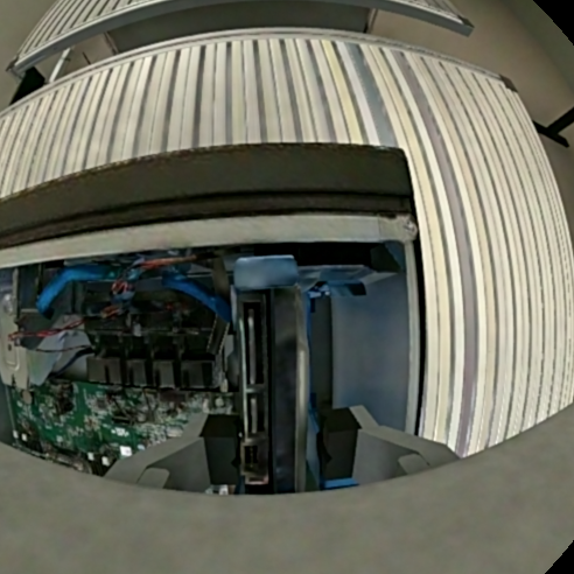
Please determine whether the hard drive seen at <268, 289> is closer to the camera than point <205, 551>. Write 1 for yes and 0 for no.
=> 0
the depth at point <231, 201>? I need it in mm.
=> 100 mm
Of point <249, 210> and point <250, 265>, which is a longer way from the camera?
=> point <249, 210>
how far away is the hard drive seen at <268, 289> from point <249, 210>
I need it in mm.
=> 31 mm
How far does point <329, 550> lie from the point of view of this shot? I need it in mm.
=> 22 mm
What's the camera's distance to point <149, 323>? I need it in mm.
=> 157 mm
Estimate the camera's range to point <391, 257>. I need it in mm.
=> 124 mm
